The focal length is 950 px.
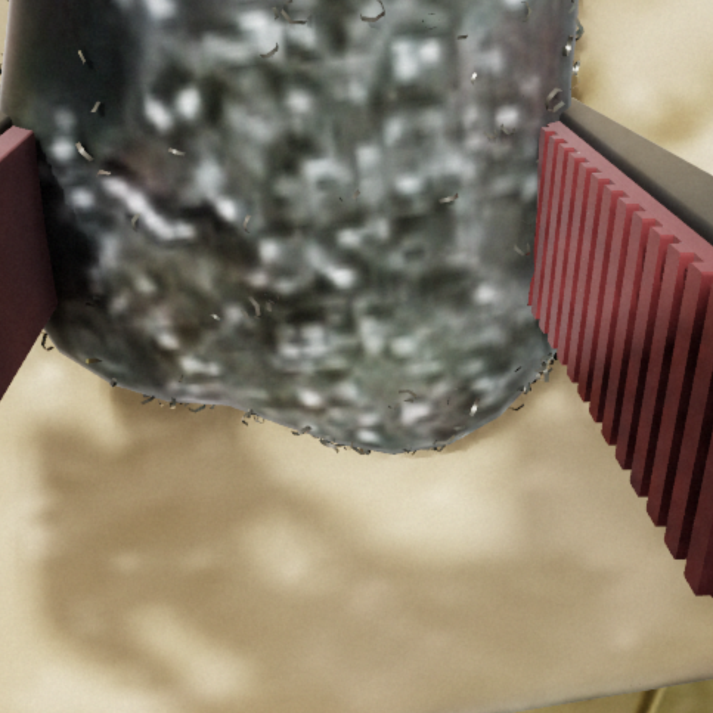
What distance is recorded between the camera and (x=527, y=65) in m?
0.105

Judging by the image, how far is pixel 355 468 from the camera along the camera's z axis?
14.9cm

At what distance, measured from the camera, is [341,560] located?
15.3 centimetres

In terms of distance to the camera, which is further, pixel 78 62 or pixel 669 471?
pixel 78 62

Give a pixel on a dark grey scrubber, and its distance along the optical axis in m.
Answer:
(226, 86), 0.098 m

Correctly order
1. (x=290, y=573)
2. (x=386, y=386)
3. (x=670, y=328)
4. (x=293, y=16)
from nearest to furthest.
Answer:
(x=670, y=328) → (x=293, y=16) → (x=386, y=386) → (x=290, y=573)

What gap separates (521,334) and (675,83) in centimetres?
4.7

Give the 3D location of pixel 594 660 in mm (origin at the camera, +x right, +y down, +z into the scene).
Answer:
(40, 51, 161)

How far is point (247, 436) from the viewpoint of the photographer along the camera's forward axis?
14.6 cm

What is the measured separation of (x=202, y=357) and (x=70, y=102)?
34 millimetres

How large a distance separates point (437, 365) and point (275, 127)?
0.035 meters

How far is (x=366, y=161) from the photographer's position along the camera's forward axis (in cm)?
10.2

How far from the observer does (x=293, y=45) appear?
0.096 meters

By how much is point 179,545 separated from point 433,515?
41 mm

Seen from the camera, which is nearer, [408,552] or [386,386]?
[386,386]

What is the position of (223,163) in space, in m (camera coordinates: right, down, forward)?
(-0.014, -0.021, 0.101)

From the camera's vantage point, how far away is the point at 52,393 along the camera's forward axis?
142 millimetres

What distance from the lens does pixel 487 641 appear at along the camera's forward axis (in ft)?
0.520
